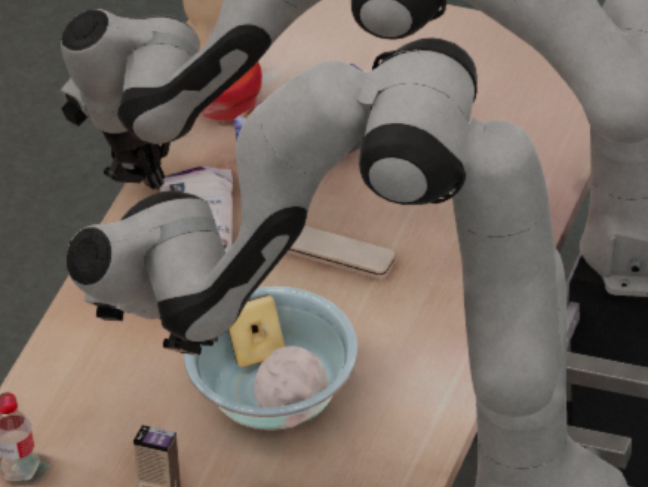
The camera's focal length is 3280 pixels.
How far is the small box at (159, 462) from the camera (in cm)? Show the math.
Actual span ≈ 5.4 cm
Opposite edges: (135, 465), (177, 461)
Span in the image = sqrt((177 - 135)^2 + (465 - 461)^2) = 42 px
Depth = focal length * actual span / span in the image = 3280 * 5.4 / 42 = 421.7 cm
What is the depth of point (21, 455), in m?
4.20
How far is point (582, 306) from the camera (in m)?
4.47
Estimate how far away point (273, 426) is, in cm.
425.8
